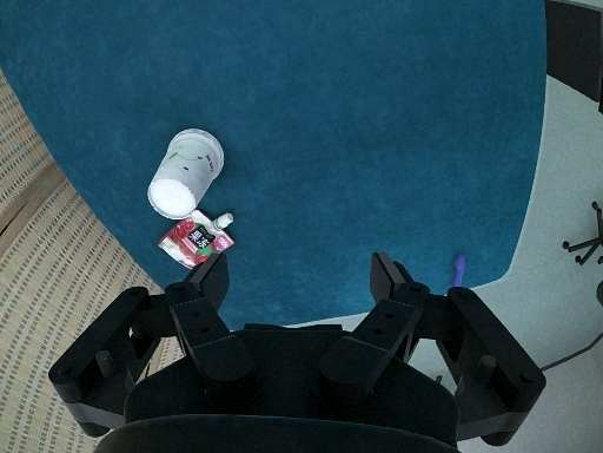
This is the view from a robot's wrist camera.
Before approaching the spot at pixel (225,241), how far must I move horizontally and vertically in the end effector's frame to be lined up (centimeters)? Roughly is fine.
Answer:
left: 12cm, then down: 8cm
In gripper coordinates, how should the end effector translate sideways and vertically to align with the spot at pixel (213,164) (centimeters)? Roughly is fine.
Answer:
left: 10cm, then up: 4cm
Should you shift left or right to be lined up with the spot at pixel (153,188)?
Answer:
left
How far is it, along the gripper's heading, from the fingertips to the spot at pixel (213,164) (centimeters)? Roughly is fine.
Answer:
18cm
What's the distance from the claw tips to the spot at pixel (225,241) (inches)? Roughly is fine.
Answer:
12in
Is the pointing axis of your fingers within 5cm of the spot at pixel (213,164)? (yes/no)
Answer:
no
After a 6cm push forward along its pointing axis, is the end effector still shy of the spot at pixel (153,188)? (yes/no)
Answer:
yes
